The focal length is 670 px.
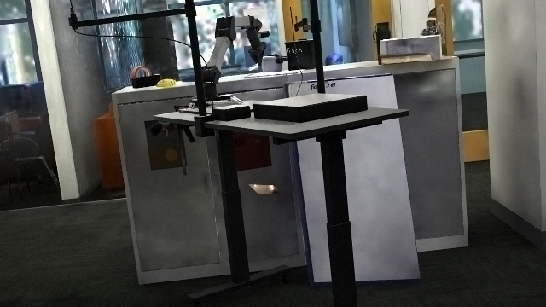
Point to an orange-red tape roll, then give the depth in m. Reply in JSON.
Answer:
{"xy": [150, 79], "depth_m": 3.737}

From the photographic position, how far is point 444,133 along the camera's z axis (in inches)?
143.31

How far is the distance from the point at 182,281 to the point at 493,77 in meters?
2.193

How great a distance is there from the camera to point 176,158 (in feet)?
11.738

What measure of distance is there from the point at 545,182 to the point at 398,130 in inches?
34.11

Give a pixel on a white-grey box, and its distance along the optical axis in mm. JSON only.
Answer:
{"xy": [427, 41], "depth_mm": 3490}

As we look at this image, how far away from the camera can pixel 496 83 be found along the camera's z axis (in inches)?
158.50

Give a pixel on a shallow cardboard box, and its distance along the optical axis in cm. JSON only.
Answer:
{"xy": [383, 60], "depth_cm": 355.8}

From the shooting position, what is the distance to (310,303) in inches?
126.05

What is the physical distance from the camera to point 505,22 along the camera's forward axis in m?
3.777

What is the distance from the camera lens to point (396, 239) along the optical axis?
3331 millimetres

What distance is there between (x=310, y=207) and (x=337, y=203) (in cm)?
91.2

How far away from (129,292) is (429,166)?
1.752m

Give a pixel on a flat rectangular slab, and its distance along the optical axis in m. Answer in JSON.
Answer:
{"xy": [320, 105], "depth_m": 2.472}

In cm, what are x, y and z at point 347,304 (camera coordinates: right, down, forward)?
(28.5, 57.5, 257.6)

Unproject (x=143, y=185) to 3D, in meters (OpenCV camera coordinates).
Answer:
(-0.689, 0.171, 3.595)

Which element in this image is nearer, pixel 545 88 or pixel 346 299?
pixel 346 299

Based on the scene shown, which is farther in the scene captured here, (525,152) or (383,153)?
(525,152)

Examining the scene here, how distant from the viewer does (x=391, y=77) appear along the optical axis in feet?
11.025

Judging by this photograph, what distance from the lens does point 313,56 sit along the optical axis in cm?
377.9
